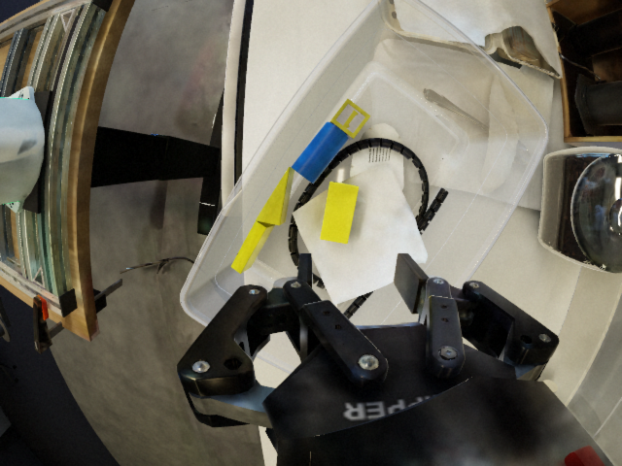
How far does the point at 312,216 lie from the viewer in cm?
29.5

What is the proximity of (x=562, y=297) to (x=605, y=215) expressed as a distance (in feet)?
0.91

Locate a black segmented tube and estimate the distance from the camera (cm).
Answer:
(402, 151), 27.4 cm

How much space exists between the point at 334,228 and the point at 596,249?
11.73 inches

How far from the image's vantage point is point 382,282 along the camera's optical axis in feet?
0.96

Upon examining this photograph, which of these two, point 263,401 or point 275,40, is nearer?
point 263,401

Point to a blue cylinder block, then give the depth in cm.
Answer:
(330, 147), 25.7 cm

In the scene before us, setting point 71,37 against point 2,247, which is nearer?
point 71,37

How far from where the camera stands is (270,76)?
27.2 centimetres

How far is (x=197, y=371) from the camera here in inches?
2.68

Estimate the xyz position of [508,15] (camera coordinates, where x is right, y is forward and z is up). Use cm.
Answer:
(24.3, 19.6, 26.9)

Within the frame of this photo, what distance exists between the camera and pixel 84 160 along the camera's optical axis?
285mm

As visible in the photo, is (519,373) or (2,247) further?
(2,247)

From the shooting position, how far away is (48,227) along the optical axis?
0.846 ft

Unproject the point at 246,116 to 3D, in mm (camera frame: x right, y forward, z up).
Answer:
(-73, 283, 130)

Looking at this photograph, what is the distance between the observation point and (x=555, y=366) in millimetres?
352

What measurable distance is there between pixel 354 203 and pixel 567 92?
403 millimetres

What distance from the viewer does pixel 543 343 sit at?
7.0 cm

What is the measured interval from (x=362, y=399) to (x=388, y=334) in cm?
3.3
